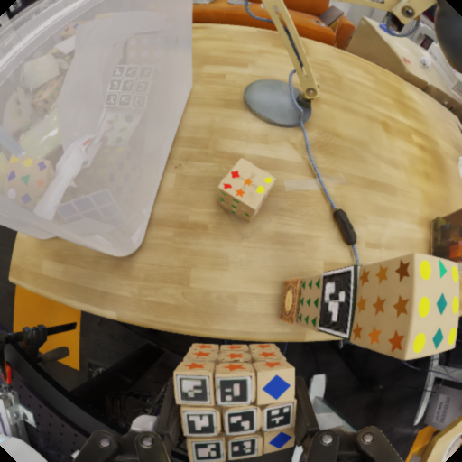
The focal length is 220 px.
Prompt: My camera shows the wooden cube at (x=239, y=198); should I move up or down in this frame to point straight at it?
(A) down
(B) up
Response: B

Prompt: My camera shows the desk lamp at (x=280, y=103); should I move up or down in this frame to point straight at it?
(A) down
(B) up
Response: B

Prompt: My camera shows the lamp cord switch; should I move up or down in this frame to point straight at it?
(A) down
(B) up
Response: B

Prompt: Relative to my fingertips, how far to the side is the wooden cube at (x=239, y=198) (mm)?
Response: 8mm to the right

